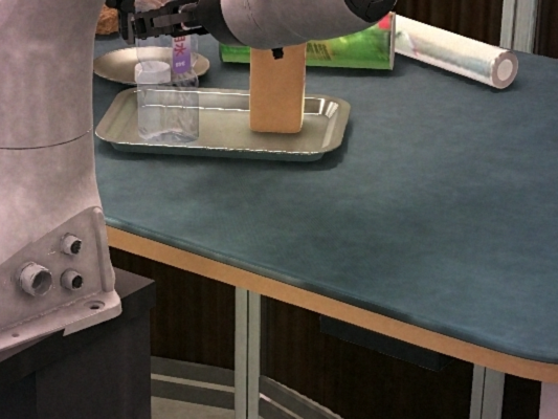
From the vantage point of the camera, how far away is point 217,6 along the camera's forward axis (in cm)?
168.2

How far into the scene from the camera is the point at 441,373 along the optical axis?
247.5 centimetres

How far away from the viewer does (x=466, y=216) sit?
1706 mm

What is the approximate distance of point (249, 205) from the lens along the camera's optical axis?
1.723m

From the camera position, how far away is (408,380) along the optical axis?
2.524 m

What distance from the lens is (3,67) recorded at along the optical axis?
138.9cm

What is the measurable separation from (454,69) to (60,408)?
77.3cm

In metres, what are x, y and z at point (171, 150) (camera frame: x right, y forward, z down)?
(-0.107, 1.836, -0.059)

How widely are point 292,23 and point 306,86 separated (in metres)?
0.457

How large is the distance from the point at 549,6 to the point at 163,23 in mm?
654

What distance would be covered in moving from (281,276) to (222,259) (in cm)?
6.4

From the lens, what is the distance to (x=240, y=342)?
278.0 centimetres

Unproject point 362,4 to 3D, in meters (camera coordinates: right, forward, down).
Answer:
(0.070, 1.540, -0.170)

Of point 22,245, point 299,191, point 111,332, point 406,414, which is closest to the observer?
point 22,245

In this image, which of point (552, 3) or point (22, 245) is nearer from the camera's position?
point (22, 245)

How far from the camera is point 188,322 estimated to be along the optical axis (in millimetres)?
2815

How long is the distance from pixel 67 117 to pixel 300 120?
50.9cm

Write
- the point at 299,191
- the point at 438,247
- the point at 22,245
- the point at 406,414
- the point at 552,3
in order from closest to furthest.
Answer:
the point at 22,245
the point at 438,247
the point at 299,191
the point at 552,3
the point at 406,414

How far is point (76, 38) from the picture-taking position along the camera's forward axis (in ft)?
4.591

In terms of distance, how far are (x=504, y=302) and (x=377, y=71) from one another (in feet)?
2.014

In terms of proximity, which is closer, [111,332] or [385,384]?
[111,332]

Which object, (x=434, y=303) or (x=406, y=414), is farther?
(x=406, y=414)

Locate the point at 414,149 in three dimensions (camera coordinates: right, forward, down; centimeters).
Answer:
(13.6, 186.8, -6.1)
